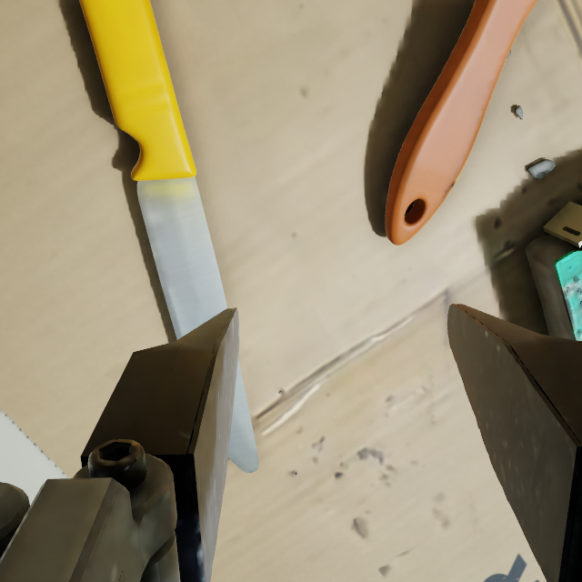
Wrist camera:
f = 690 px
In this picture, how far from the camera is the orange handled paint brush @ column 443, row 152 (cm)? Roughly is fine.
24 centimetres

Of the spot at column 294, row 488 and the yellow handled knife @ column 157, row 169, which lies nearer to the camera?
the yellow handled knife @ column 157, row 169

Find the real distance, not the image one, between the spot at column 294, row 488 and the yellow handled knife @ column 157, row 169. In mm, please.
150 millimetres

